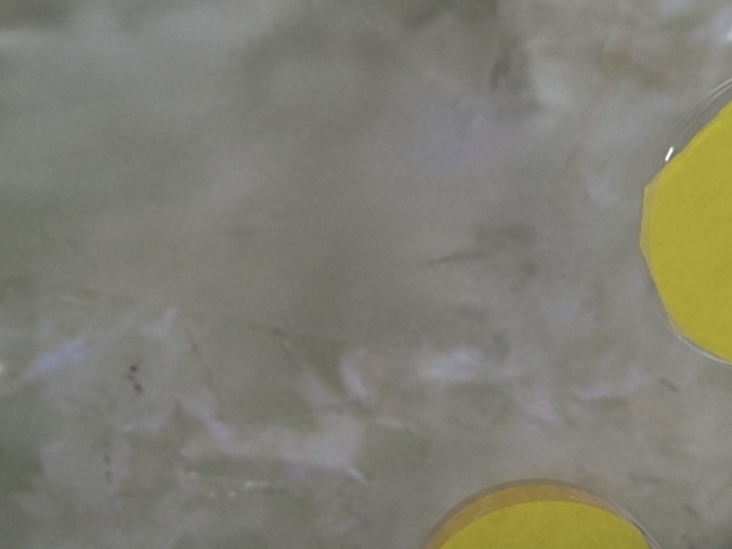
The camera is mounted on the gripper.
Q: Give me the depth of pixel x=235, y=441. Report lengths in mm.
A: I'd estimate 165 mm.
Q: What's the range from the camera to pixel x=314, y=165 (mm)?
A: It's 157 mm away.
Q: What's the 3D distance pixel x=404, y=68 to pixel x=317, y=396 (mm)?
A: roughly 97 mm
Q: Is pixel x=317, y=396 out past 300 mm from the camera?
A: No
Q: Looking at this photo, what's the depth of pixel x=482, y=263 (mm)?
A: Somewhere near 156 mm.
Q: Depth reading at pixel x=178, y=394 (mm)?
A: Approximately 165 mm.
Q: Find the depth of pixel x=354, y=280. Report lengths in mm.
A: It's roughly 159 mm from the lens.
